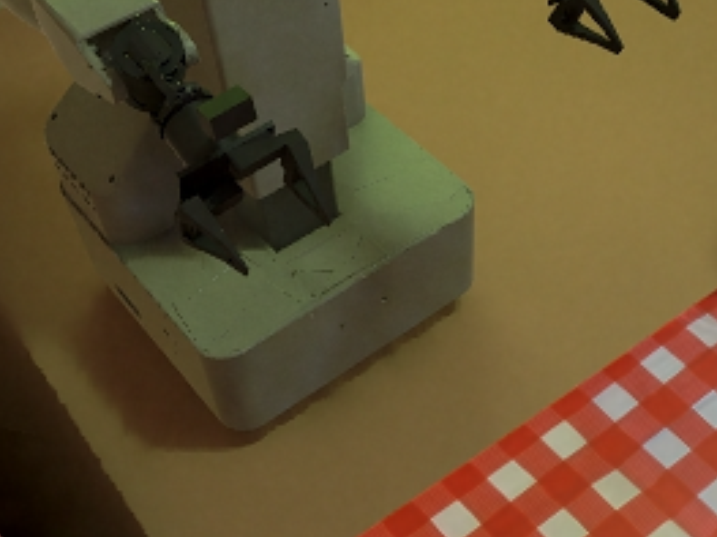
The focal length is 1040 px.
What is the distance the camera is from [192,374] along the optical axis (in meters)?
1.591

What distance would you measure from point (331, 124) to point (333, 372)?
1.312ft

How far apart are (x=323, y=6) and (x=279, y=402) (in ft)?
1.949

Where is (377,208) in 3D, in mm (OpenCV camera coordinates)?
(30, -92, 1615)

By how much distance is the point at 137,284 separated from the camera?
5.153 feet

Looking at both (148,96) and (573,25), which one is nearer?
(148,96)

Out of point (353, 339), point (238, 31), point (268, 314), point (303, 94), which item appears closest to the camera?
point (238, 31)

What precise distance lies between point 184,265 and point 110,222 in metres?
0.125

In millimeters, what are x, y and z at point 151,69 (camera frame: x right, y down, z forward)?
(-183, -176, 949)

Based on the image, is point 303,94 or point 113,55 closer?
point 113,55

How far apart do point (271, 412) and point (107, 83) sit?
2.407ft

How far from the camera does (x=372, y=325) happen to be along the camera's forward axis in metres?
1.616

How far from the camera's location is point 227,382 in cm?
149.3

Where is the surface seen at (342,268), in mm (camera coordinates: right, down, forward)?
(-24, 0, 1539)

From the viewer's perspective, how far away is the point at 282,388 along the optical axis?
156.4cm

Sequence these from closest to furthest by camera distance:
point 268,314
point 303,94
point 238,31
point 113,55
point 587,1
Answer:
point 113,55 < point 587,1 < point 238,31 < point 303,94 < point 268,314

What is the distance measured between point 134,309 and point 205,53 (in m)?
0.572

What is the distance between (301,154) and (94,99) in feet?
2.431

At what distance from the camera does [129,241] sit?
1596 mm

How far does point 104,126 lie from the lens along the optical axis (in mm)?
1562

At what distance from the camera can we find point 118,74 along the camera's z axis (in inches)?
38.09

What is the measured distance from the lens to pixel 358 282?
60.00 inches

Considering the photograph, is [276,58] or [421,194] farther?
[421,194]
